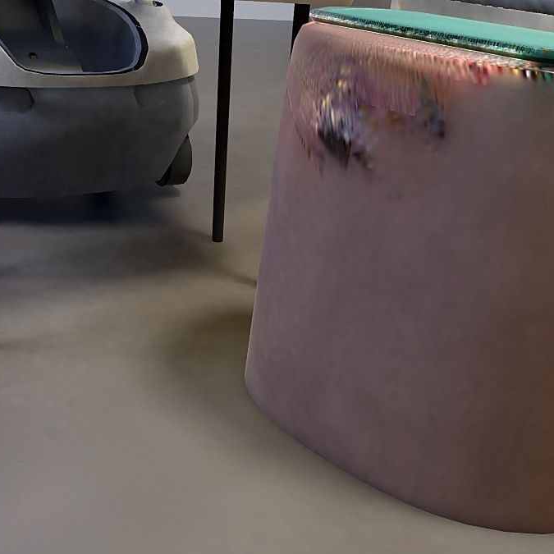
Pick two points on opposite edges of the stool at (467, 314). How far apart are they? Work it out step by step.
Physical span: about 44.4 cm
Endpoints: (439, 516), (505, 56)
Apparent span = sqrt((505 - 439)^2 + (516 - 56)^2) = 465 px
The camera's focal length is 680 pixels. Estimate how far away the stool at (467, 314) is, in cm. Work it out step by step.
Distance from the camera = focal length * physical span / apparent span = 680 * 44.4 / 465 = 64.9 cm
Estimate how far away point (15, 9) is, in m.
1.424
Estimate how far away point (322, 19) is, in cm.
68.5
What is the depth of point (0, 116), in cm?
115.8
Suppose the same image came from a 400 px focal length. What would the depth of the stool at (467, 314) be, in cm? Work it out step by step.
Distance from the camera = focal length * physical span / apparent span = 400 * 44.4 / 465 = 38.2 cm
